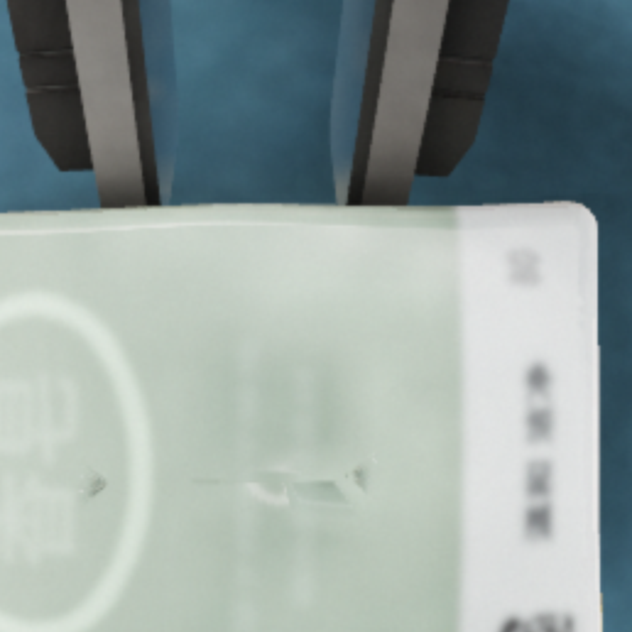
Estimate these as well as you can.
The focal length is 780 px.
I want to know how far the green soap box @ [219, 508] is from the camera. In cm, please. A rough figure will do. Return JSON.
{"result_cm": 7}
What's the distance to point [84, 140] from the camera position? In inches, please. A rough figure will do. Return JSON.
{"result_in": 3}
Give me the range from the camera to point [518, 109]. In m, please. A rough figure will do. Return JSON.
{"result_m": 0.16}
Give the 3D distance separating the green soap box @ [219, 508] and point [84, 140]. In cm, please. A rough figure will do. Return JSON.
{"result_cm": 4}
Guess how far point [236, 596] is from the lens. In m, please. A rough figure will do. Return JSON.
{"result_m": 0.07}
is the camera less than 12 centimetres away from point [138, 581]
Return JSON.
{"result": true}
